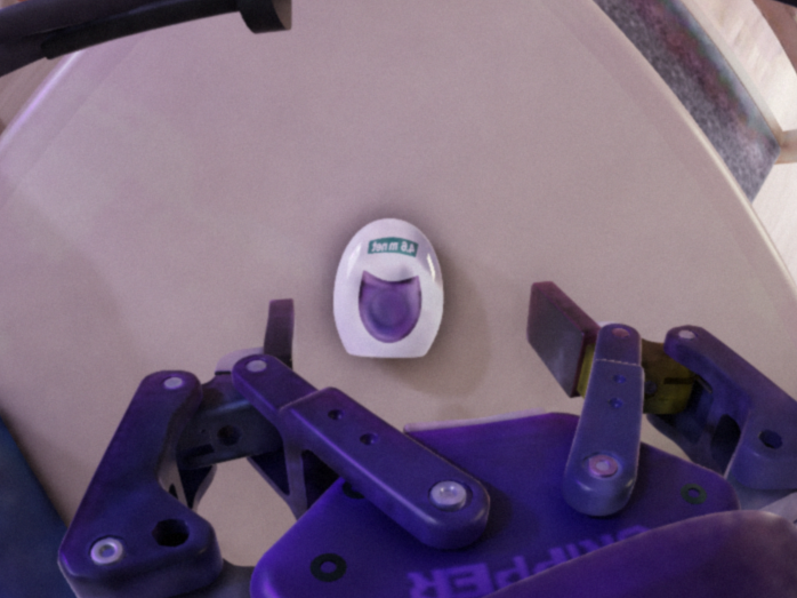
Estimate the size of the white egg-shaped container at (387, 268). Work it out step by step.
Actual span ≈ 5.0 cm
Opposite edges: (388, 218), (388, 357)
Span in the image = 357 − 218 = 139 px
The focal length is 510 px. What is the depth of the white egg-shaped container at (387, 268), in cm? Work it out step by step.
Distance from the camera = focal length × actual span ÷ span in the image = 510 × 5.0 ÷ 139 = 18.3 cm
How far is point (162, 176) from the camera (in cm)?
19.8
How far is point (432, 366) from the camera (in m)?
0.202
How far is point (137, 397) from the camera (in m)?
0.099
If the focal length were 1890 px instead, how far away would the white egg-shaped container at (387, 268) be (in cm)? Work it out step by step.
Distance from the camera = focal length × actual span ÷ span in the image = 1890 × 5.0 ÷ 139 = 68.0 cm
